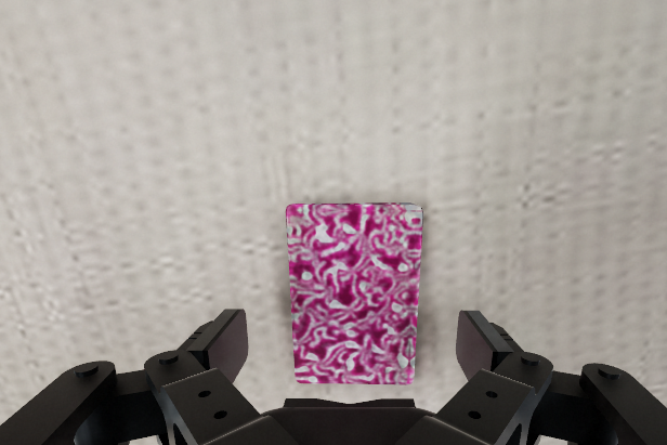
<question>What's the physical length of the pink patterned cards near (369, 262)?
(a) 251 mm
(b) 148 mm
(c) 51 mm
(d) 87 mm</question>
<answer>(d)</answer>
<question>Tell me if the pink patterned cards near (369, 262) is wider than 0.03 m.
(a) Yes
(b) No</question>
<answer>(a)</answer>
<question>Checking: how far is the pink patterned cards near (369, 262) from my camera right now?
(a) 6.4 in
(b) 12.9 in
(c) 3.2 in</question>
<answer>(a)</answer>
